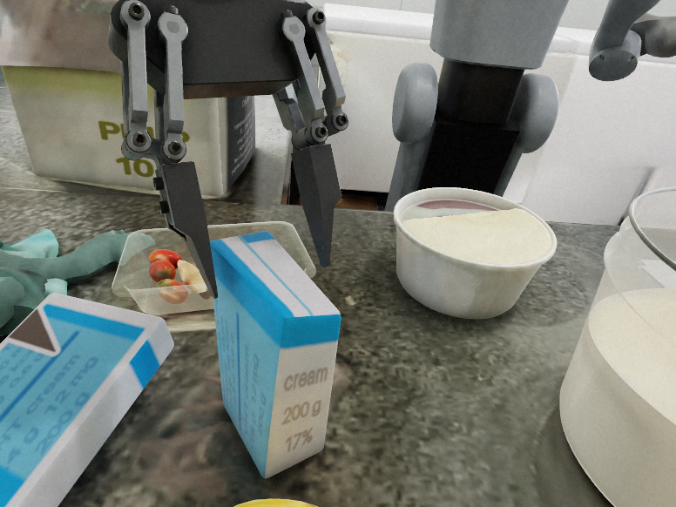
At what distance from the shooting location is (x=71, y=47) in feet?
1.374

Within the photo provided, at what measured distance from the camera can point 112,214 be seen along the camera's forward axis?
0.459m

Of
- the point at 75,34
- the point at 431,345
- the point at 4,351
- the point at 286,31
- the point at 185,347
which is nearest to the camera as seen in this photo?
the point at 286,31

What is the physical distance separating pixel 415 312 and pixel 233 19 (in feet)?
0.879

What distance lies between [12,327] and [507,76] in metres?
0.746

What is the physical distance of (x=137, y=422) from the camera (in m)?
0.264

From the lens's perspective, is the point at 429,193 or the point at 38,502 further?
the point at 429,193

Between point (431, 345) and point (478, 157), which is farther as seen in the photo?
point (478, 157)

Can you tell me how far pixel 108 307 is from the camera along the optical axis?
0.264 meters

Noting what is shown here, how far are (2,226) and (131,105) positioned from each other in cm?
36.1

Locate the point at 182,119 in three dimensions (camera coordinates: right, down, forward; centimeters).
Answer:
(-6.0, -5.2, 16.9)

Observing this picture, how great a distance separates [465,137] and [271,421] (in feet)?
2.284

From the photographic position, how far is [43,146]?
0.492m

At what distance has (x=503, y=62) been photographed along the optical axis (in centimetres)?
70.5

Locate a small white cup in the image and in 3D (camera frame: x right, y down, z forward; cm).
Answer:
(453, 268), at (8.9, 1.2, 34.3)

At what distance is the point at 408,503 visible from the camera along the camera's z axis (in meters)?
0.243

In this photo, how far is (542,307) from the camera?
403mm

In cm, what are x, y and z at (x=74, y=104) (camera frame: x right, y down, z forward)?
(-28.2, -15.9, 46.4)
